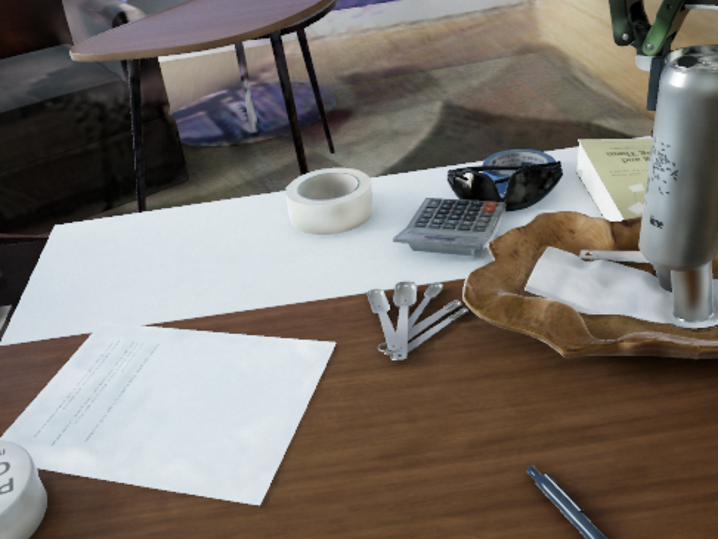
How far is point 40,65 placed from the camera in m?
2.092

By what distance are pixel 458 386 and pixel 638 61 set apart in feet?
0.997

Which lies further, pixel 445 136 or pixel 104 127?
pixel 445 136

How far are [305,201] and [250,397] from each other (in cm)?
32.6

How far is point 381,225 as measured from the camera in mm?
954

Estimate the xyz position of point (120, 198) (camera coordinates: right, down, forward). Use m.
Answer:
(-0.660, -0.195, 2.029)

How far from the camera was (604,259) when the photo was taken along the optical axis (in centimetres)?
75.7

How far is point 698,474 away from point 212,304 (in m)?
0.512

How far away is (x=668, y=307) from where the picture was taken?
2.380ft

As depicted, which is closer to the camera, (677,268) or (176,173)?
(677,268)

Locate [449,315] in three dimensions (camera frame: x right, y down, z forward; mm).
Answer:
(93, 48, 773)

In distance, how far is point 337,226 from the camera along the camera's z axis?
36.97 inches

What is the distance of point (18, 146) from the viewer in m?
1.818

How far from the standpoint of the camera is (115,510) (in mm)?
585

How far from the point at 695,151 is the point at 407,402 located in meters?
0.305

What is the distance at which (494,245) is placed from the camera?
2.555 ft

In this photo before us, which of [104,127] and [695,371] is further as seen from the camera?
[104,127]
